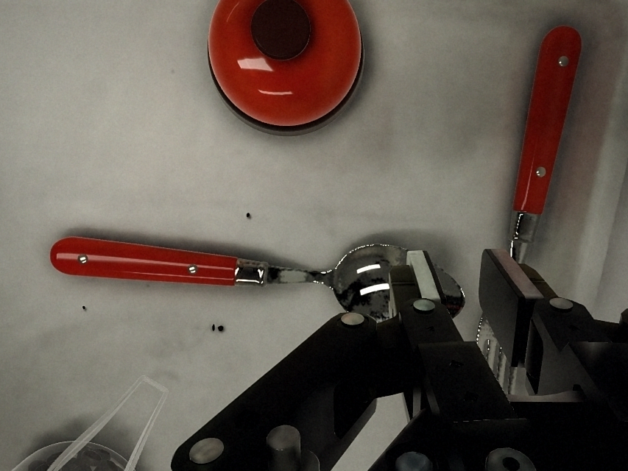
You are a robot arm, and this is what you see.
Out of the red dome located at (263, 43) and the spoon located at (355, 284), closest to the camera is the red dome.
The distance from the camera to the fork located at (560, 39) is 0.219 m.
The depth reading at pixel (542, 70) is 0.222 m.
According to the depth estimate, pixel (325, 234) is 0.238 m from the camera.
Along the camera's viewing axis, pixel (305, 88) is 0.197 m out.
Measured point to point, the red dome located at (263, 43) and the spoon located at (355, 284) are 0.118 m apart.
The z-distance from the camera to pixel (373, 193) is 0.236 m.
